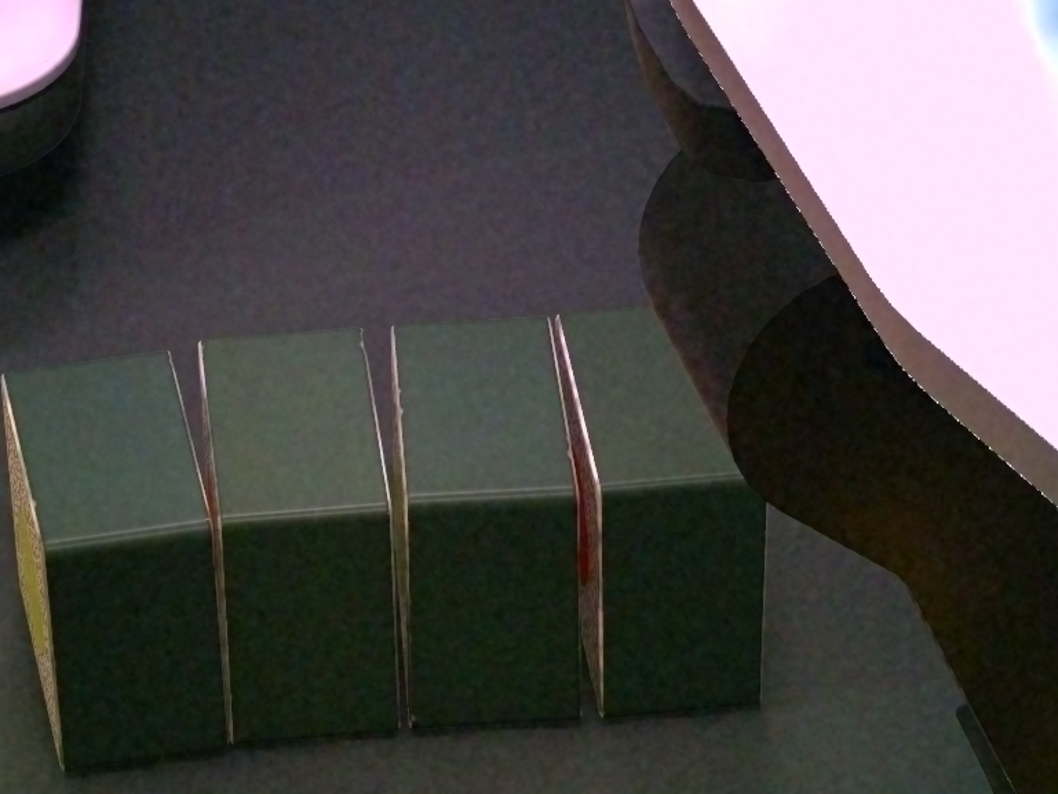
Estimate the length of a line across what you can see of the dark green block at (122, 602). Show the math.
Actual span ≈ 5.1 cm
Opposite edges: (88, 361), (145, 759)
Span in the image = √((145 - 88)² + (759 - 361)²) = 402 px
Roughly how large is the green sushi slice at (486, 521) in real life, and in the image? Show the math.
Actual span ≈ 5.2 cm
Opposite edges: (476, 319), (498, 724)
Span in the image = √((498 - 476)² + (724 - 319)²) = 406 px
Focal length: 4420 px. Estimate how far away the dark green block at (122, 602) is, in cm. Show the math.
Depth = focal length · actual span / span in the image = 4420 · 5.1 / 402 = 56.1 cm
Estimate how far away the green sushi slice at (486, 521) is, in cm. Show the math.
Depth = focal length · actual span / span in the image = 4420 · 5.2 / 406 = 56.6 cm
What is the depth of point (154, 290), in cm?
63.6
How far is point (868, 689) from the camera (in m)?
0.56
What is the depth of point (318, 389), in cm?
55.6
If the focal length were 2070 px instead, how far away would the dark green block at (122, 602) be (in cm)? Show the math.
Depth = focal length · actual span / span in the image = 2070 · 5.1 / 402 = 26.3 cm
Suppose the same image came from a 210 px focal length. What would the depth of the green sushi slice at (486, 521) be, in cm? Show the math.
Depth = focal length · actual span / span in the image = 210 · 5.2 / 406 = 2.7 cm
